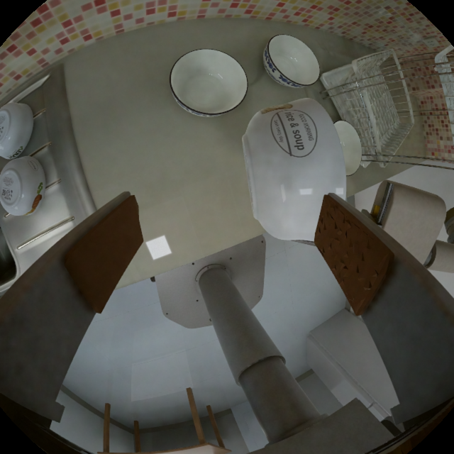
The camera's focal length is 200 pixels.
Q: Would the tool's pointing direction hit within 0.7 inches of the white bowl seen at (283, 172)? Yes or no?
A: No
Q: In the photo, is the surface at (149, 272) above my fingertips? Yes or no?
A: No.
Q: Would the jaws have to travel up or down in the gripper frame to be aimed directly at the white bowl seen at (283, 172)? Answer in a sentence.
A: In gripper coordinates, the vertical direction toward the white bowl seen at (283, 172) is up.
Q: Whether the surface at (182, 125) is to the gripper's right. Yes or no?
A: No
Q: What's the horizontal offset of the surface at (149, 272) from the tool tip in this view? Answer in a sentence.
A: I'd say 7.3 inches left.
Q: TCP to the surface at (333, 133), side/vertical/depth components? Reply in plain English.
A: 2.8 inches right, 1.6 inches up and 1.9 inches forward, relative to the hand.
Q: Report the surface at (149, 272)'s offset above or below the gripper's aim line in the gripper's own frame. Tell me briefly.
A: Estimate: 10.3 inches down.
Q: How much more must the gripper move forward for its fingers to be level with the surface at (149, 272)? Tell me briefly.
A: About 9.9 inches along the axis.
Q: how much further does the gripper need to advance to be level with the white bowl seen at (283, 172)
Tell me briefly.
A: About 1.9 inches along the axis.
